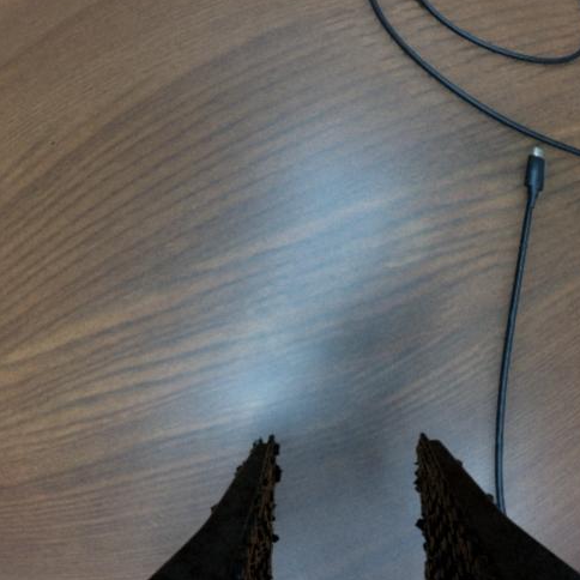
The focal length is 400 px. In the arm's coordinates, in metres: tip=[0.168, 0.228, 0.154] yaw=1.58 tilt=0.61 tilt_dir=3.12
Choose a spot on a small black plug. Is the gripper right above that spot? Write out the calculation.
Small black plug: pixel (535, 161)
Where the gripper would land: (334, 397)
Error right in the image ≈ 0.110 m
Error up in the image ≈ 0.120 m
Image right, in the arm's axes = (cos(yaw), sin(yaw)) = (cos(1.58), sin(1.58)) = (-0.009, 1.000)
Image up, in the arm's axes = (-sin(yaw), cos(yaw)) = (-1.000, -0.009)
Move = error right · image right + error up · image up = 0.110 · (-0.009, 1.000) + 0.120 · (-1.000, -0.009) = (-0.121, 0.109) m
Goal = tip + move = (0.168, 0.228) + (-0.121, 0.109) = (0.047, 0.337) m
Distance to move = √((-0.121)² + 0.109²) = 0.163 m
Lined up (within 0.02 m)? 0.163 ≥ 0.02, so no
